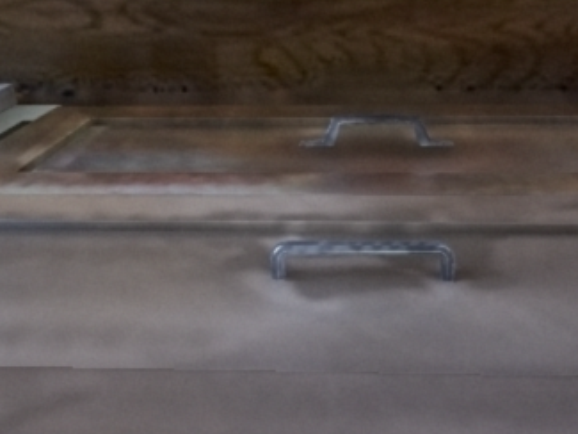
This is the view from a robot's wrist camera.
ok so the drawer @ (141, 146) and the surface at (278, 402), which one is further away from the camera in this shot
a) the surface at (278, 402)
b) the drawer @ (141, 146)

b

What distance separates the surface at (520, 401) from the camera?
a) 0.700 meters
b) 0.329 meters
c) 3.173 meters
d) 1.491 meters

b

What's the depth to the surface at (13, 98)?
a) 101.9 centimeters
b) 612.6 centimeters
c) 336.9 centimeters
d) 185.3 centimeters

a

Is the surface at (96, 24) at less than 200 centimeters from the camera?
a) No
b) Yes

b

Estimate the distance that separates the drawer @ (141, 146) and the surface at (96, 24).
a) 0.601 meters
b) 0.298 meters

b

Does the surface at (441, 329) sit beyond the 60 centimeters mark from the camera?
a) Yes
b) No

b

